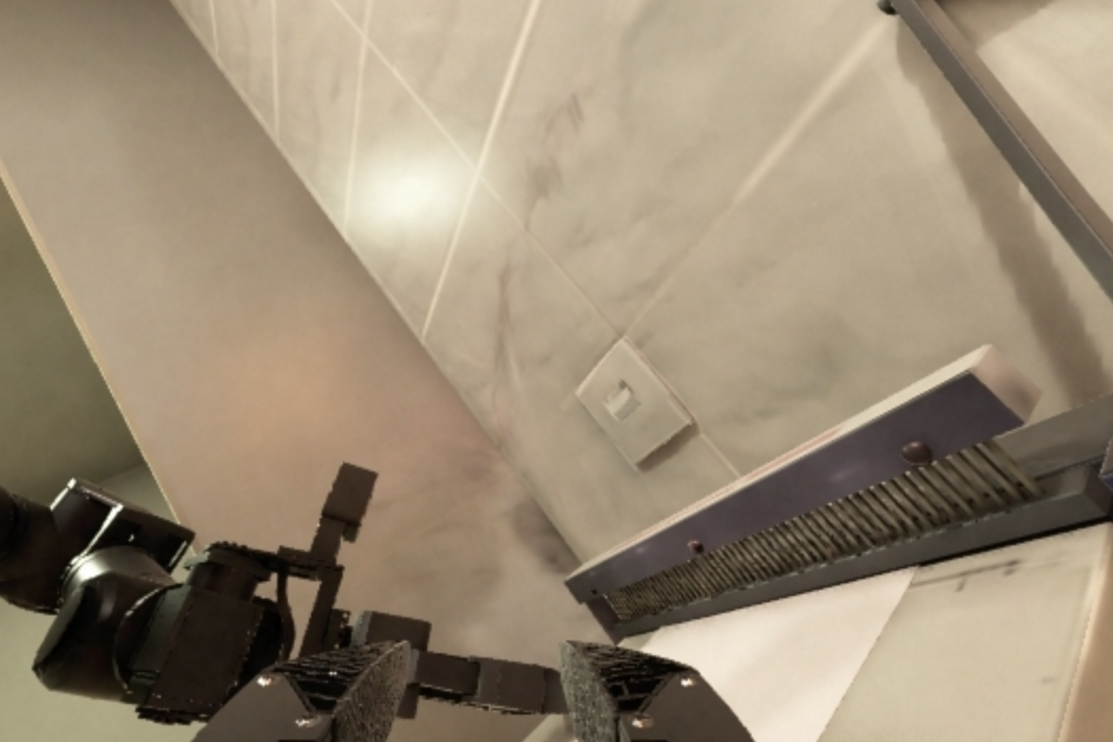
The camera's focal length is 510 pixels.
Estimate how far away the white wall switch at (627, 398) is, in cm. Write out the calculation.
Physical span ≈ 11.6 cm
Edge pixels: (599, 364), (666, 443)
Span in pixels = √((666 - 599)² + (443 - 364)²) = 104 px
Depth = focal length × physical span / span in pixels = 510 × 11.6 / 104 = 56.9 cm
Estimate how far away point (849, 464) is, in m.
0.231
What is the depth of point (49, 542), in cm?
49.3
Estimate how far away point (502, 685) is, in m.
0.325
